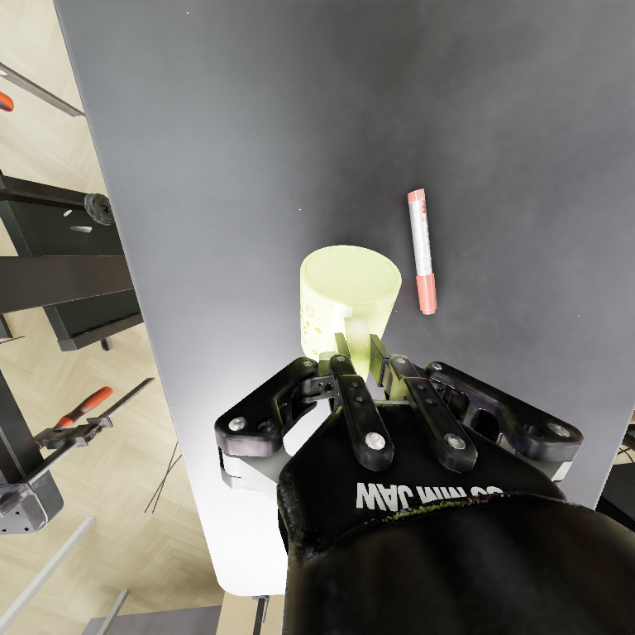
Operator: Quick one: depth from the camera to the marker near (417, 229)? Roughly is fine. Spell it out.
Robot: Twenty-five centimetres
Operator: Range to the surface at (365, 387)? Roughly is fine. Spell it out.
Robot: Nine centimetres
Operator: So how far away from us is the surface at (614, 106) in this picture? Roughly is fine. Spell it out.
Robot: Twenty-three centimetres
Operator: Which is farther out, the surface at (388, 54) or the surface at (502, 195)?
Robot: The surface at (502, 195)
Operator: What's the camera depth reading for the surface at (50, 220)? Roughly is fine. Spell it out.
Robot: Fifty-four centimetres
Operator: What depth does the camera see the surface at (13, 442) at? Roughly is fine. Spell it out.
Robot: Twenty-eight centimetres
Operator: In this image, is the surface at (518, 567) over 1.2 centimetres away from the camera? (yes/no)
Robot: Yes
